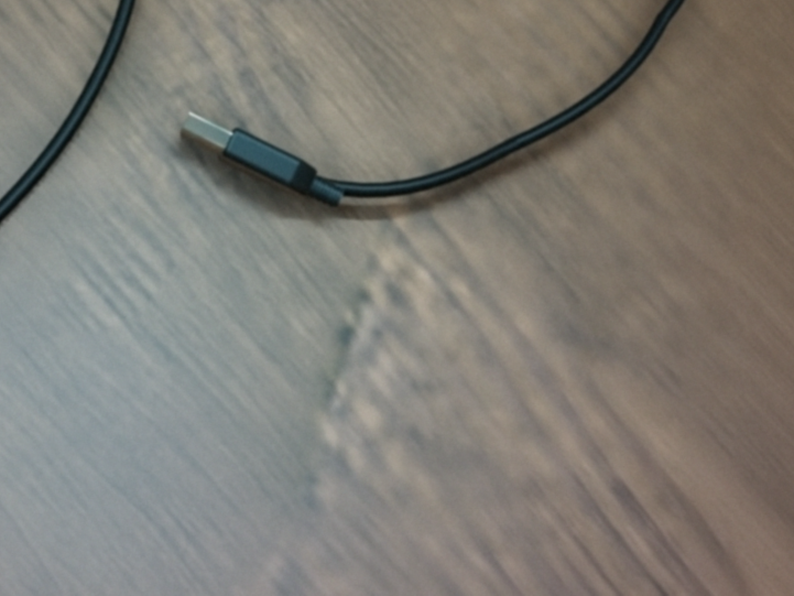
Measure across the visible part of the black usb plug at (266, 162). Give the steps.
Real size ≈ 4.3 cm
Edge pixels: (185, 122), (341, 199)
Size in the image = √((341 − 185)² + (199 − 122)²) = 174 px
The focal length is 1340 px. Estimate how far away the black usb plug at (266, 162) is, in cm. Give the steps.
Depth = focal length × real size ÷ size in the image = 1340 × 4.3 ÷ 174 = 33.1 cm
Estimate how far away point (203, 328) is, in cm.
32.5
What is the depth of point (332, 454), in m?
0.324
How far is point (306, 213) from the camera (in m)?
0.346
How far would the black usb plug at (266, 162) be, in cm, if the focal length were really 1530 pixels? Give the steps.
Depth = focal length × real size ÷ size in the image = 1530 × 4.3 ÷ 174 = 37.8 cm
